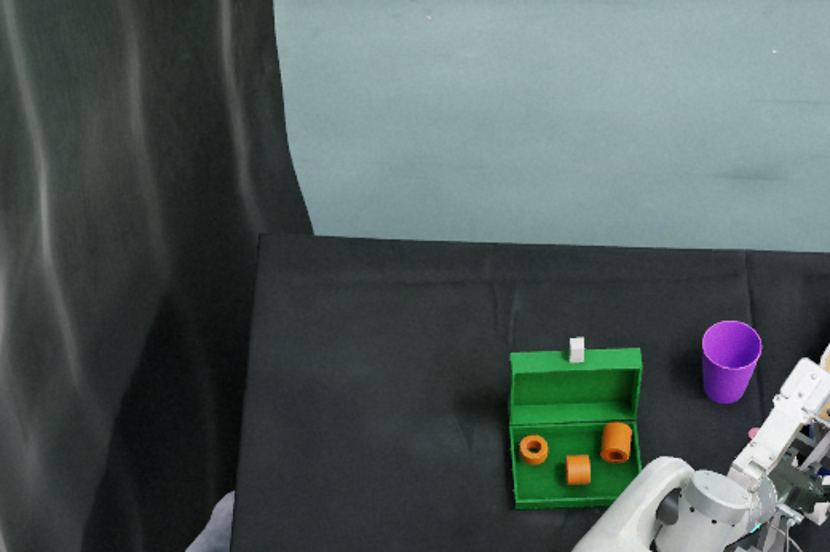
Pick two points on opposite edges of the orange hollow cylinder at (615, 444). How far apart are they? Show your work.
Physical span ≈ 4.2 cm
Opposite edges: (614, 462), (618, 423)
Apparent span = √((618 − 614)² + (462 − 423)²) = 39 px
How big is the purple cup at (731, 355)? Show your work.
Physical span ≈ 9.2 cm
Opposite edges: (731, 321), (731, 403)
Apparent span = 403 − 321 = 82 px
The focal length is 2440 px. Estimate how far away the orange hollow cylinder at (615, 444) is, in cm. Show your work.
Depth = focal length × physical span ÷ apparent span = 2440 × 4.2 ÷ 39 = 262.8 cm
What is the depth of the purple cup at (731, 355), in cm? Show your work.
Depth = focal length × physical span ÷ apparent span = 2440 × 9.2 ÷ 82 = 273.8 cm
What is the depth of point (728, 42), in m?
2.87
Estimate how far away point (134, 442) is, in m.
3.04
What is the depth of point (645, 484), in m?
2.19
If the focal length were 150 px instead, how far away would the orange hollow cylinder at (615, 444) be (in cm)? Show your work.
Depth = focal length × physical span ÷ apparent span = 150 × 4.2 ÷ 39 = 16.2 cm
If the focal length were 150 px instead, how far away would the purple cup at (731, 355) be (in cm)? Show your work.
Depth = focal length × physical span ÷ apparent span = 150 × 9.2 ÷ 82 = 16.8 cm
